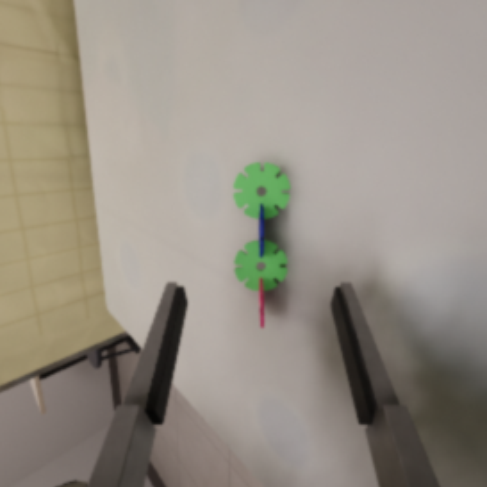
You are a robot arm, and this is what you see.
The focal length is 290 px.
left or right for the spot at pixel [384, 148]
right

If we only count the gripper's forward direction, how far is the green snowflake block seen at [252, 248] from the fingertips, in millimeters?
48

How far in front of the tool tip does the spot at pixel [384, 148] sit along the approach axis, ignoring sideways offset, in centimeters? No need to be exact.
4

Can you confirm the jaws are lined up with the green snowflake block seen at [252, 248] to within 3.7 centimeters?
Yes

